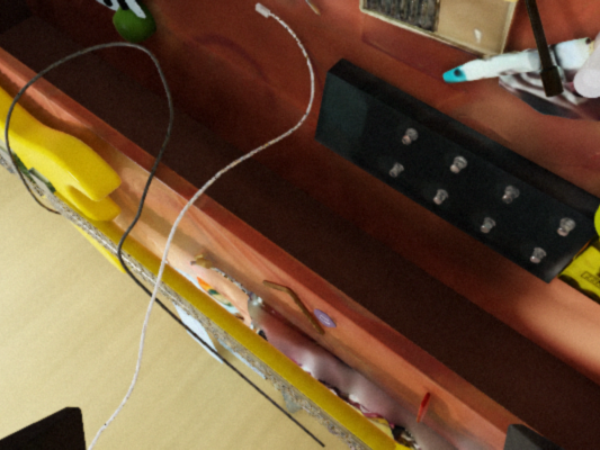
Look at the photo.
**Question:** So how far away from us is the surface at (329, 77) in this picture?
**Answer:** 60.7 centimeters

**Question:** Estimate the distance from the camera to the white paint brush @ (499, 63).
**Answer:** 46.5 centimeters

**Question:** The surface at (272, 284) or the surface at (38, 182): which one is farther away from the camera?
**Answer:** the surface at (38, 182)

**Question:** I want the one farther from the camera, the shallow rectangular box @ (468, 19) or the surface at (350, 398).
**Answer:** the surface at (350, 398)

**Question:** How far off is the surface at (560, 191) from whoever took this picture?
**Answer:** 52.1 centimeters

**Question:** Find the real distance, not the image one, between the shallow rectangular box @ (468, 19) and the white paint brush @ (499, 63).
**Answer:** 4.9 centimeters

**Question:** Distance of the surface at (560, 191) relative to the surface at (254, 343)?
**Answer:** 34.3 centimeters

